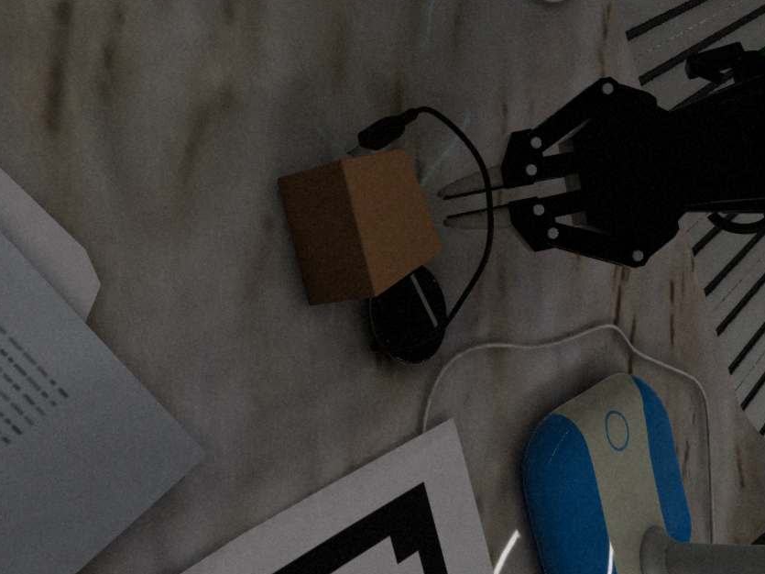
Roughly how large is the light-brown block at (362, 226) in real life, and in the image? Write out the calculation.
Actual size: about 7.0 cm
Endpoints: (345, 158), (380, 294)
Size in pixels = sqrt((380 - 345)^2 + (294 - 158)^2) = 140 px
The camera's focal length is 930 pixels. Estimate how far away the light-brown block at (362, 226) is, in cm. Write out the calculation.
Distance = focal length * actual size / size in pixels = 930 * 7.0 / 140 = 46.5 cm
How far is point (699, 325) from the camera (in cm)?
82.0
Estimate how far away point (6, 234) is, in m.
0.389
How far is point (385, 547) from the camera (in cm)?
52.3
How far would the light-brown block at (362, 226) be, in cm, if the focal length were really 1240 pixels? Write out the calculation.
Distance = focal length * actual size / size in pixels = 1240 * 7.0 / 140 = 62.0 cm
